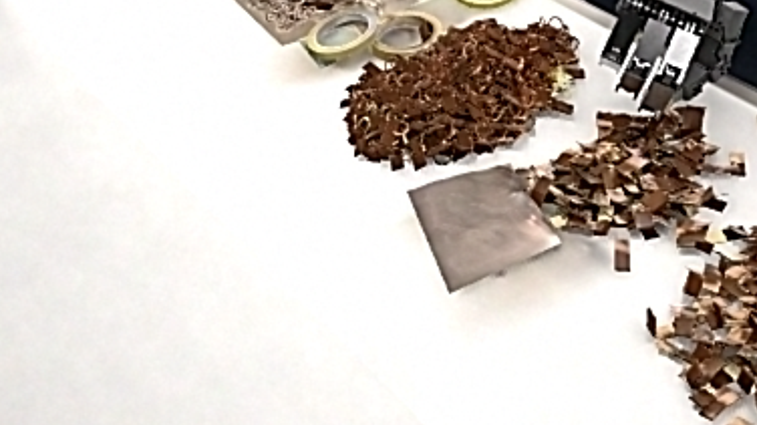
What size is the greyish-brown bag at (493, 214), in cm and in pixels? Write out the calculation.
Real span ≈ 11.8 cm
Edge pixels: (428, 242), (532, 199)
Apparent span = √((532 − 428)² + (242 − 199)²) = 113 px
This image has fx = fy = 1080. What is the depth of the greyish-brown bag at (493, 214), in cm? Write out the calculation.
Depth = focal length × real span ÷ apparent span = 1080 × 11.8 ÷ 113 = 112.8 cm
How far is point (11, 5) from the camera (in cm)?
161.8
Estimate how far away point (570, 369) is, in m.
0.988
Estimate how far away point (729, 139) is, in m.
1.225
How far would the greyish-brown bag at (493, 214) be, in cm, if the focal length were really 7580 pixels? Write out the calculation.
Depth = focal length × real span ÷ apparent span = 7580 × 11.8 ÷ 113 = 791.5 cm
